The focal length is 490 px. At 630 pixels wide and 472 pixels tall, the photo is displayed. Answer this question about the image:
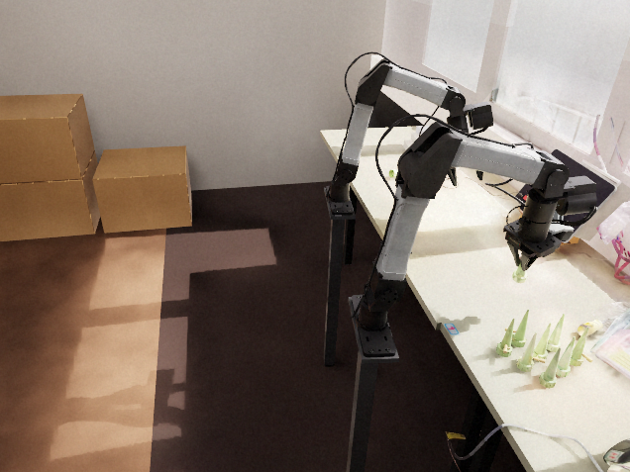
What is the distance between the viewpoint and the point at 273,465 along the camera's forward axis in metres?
1.628

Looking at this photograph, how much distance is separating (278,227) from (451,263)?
1.731 m

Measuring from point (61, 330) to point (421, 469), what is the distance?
160.2 cm

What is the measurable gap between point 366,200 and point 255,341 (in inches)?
33.53

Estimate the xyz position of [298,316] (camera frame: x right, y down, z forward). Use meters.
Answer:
(-0.076, 0.374, 2.280)

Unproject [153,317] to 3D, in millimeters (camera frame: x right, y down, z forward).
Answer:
(-743, 372, 2244)

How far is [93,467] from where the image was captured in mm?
1603

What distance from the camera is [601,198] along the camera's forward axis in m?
1.328

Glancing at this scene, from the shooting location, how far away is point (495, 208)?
1663mm

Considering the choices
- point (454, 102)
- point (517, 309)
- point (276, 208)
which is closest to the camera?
point (517, 309)

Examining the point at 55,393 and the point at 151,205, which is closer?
the point at 55,393

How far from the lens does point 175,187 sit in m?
2.811

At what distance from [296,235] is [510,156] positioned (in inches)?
81.51

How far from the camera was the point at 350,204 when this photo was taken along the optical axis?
5.251ft

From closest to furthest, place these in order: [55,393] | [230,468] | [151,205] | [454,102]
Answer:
1. [454,102]
2. [230,468]
3. [55,393]
4. [151,205]

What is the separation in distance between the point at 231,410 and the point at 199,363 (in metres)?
0.281

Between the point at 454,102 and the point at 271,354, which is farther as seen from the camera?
the point at 271,354

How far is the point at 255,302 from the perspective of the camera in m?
2.357

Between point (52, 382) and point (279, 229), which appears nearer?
point (52, 382)

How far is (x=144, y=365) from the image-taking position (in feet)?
6.527

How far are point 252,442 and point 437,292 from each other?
2.962 feet

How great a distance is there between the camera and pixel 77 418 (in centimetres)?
176.5

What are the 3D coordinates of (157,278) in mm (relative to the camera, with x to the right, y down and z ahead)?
(-806, 217, 2498)
